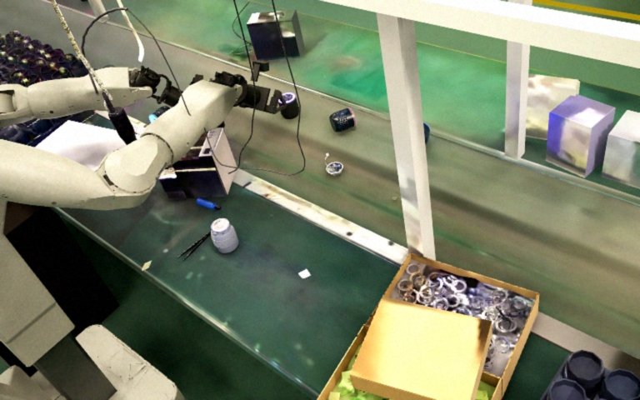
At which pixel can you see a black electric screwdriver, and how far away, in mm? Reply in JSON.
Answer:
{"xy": [122, 131], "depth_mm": 1530}

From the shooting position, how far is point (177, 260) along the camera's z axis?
1518 millimetres

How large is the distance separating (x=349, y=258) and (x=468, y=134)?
52.0 cm

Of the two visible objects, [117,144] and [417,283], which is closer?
[417,283]

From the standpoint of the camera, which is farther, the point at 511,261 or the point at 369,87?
the point at 369,87

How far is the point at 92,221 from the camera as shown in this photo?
66.73 inches

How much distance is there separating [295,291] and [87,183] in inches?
19.67

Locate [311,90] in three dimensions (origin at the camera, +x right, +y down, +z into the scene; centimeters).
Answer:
(-2.8, -35.5, 196.9)

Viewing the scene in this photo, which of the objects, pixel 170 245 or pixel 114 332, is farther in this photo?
pixel 114 332

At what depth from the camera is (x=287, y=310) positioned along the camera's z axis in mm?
1339

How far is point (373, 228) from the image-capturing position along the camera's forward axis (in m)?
1.474

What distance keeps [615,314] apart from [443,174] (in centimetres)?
54.4

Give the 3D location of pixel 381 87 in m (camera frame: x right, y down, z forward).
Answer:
(0.192, -0.351, 1.901)

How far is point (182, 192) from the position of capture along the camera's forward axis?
65.73 inches

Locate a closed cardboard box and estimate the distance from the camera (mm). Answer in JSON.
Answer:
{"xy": [412, 348], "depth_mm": 1072}

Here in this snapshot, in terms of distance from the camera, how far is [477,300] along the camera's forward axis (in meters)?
1.204

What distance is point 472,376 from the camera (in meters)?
1.013

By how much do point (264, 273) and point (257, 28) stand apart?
1.004 m

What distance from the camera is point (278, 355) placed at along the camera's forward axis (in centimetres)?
125.9
